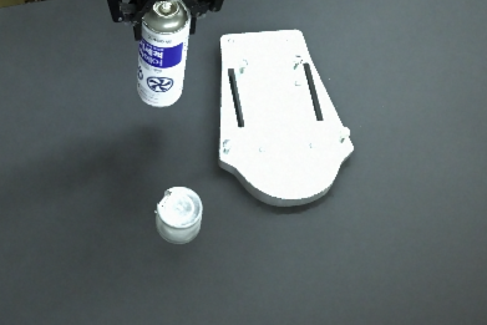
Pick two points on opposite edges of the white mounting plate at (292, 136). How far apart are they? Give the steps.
Real span ≈ 16.9 cm
Edge pixels: (219, 118), (339, 118)
Span in pixels = 339 - 219 = 120 px
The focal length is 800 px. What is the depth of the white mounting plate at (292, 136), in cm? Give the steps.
Depth = focal length · real span / span in pixels = 800 · 16.9 / 120 = 112.7 cm
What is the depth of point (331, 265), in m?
1.03
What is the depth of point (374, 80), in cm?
119.3
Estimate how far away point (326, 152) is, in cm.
110.0
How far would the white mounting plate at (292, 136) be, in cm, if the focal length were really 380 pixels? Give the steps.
Depth = focal length · real span / span in pixels = 380 · 16.9 / 120 = 53.5 cm
